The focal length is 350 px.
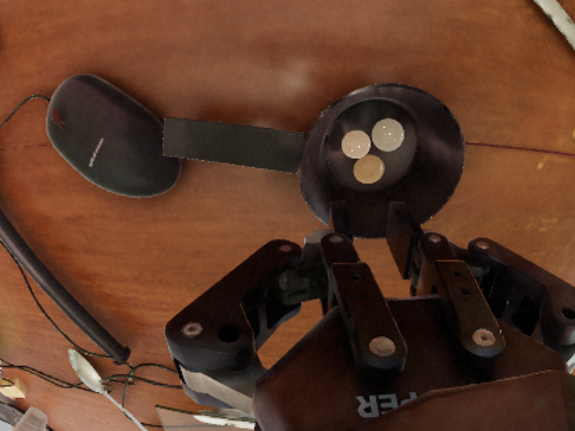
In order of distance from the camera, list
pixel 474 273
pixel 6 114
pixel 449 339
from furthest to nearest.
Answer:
1. pixel 6 114
2. pixel 474 273
3. pixel 449 339

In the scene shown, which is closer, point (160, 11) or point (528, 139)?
point (160, 11)

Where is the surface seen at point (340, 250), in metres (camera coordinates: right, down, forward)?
(0.018, 0.012, 0.119)

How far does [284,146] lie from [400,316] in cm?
11.5

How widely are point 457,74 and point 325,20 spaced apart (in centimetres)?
8.9

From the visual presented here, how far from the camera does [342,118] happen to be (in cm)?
20.9

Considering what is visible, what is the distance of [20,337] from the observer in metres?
0.336

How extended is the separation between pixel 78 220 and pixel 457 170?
0.275m

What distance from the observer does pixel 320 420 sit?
0.063 meters

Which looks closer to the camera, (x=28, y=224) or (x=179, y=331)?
(x=179, y=331)

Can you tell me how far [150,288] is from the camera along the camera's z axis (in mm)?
279

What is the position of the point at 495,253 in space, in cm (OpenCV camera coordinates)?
(7.5, 1.4, 11.3)

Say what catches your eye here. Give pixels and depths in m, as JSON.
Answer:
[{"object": "black computer mouse", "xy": [111, 139], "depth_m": 0.190}, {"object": "black rod", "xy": [64, 299], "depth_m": 0.263}, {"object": "dark measuring cup", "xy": [429, 167], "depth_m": 0.201}]

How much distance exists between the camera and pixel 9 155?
0.232 metres

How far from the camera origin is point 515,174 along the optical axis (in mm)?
219

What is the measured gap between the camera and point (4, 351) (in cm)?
35.7

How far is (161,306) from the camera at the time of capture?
28.7 centimetres

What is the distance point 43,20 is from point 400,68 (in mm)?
249
